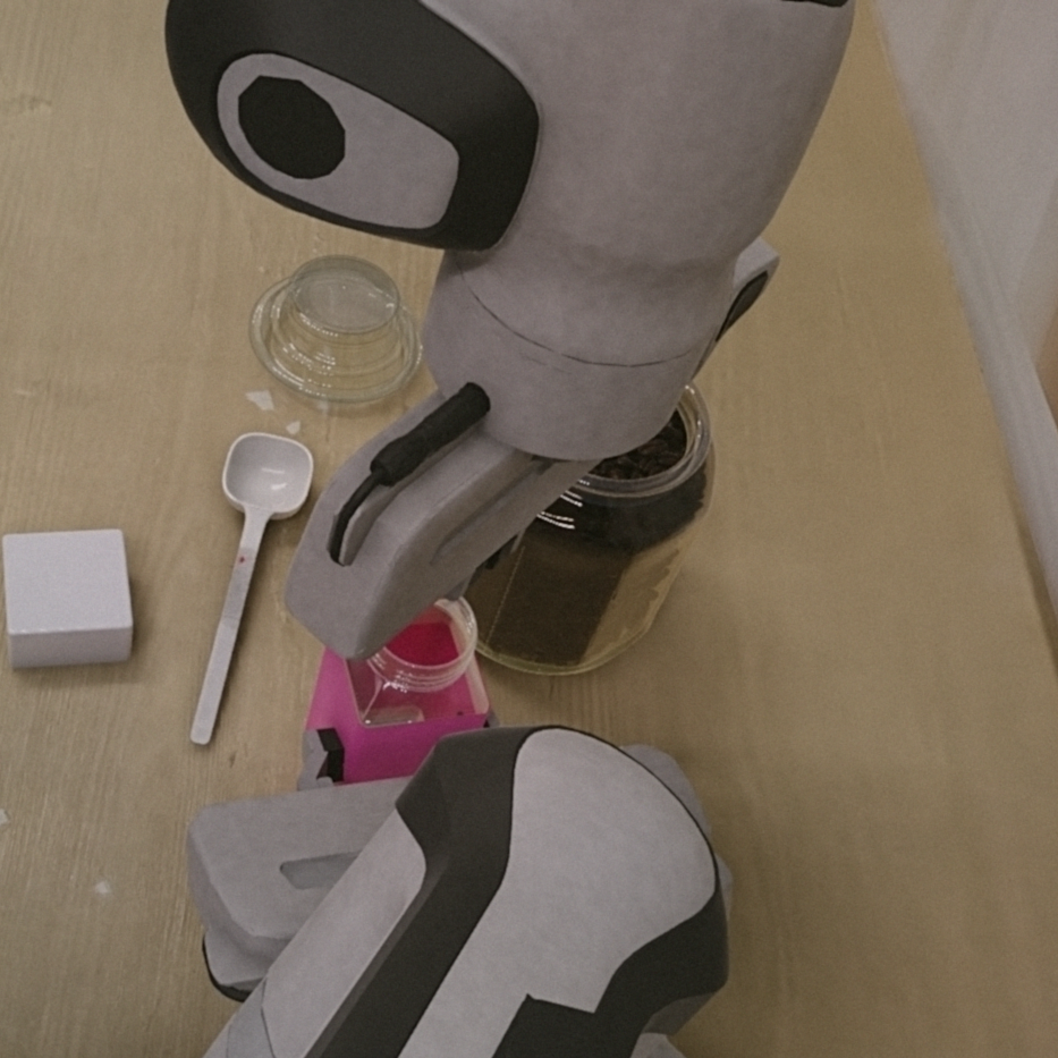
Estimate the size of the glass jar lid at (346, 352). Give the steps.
Actual size ≈ 8.1 cm
Edges: (293, 272), (379, 400)
Size in pixels = √((379 - 293)² + (400 - 272)²) = 154 px
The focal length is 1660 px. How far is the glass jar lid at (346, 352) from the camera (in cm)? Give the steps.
Depth = focal length · actual size / size in pixels = 1660 · 8.1 / 154 = 87.3 cm
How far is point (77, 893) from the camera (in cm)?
70.5
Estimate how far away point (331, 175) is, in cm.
45.0
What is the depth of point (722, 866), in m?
0.606
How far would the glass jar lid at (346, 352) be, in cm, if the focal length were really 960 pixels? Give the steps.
Depth = focal length · actual size / size in pixels = 960 · 8.1 / 154 = 50.5 cm
